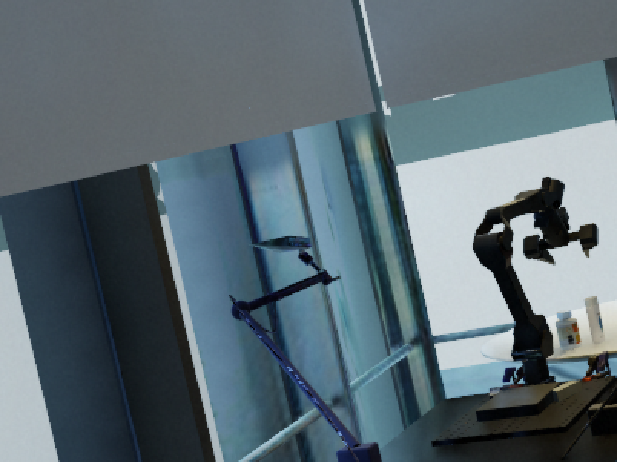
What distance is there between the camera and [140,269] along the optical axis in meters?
3.639

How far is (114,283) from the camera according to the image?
144.48 inches

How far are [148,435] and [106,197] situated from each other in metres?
0.604

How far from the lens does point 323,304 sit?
457.3 centimetres

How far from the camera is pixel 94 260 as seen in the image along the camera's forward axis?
144.68 inches

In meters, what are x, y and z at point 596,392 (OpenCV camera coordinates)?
(0.653, 0.367, 3.431)

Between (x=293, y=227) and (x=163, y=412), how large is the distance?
3.461 feet

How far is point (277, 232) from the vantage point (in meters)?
4.591

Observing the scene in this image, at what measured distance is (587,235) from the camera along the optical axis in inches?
147.41

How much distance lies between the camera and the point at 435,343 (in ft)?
17.961

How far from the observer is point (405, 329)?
544.2cm

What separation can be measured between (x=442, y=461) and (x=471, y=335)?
2298 mm

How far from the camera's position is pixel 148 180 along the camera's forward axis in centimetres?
364.2

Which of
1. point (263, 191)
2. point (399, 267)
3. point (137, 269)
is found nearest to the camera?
point (137, 269)

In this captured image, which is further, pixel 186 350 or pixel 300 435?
pixel 300 435

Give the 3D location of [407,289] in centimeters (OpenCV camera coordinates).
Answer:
(35.4, 20.9, 536.8)

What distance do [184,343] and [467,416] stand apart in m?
0.718

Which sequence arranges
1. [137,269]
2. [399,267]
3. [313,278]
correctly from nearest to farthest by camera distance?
[137,269]
[313,278]
[399,267]

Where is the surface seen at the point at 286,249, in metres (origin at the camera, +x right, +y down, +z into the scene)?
(-0.060, 0.050, 3.998)

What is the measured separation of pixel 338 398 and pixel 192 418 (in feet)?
3.366

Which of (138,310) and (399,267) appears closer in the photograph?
(138,310)

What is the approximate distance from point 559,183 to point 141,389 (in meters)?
1.158

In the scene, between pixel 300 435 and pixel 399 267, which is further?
pixel 399 267
